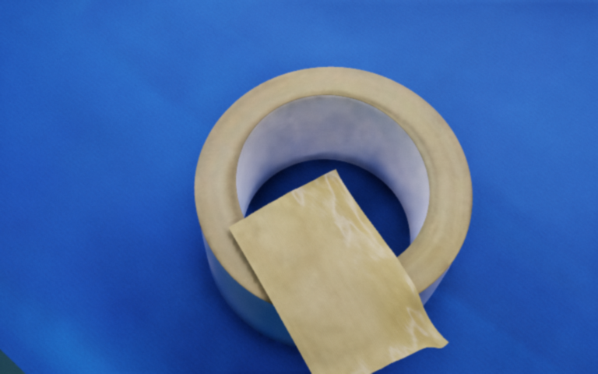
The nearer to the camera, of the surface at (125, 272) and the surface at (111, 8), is the surface at (125, 272).
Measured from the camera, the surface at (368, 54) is 428 mm away.
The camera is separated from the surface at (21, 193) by 392 mm.
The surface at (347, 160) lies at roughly 399 mm from the camera.
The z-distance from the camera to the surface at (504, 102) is 418 mm.
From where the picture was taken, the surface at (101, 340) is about 364 mm away.
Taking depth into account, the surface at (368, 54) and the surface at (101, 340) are 188 mm apart.
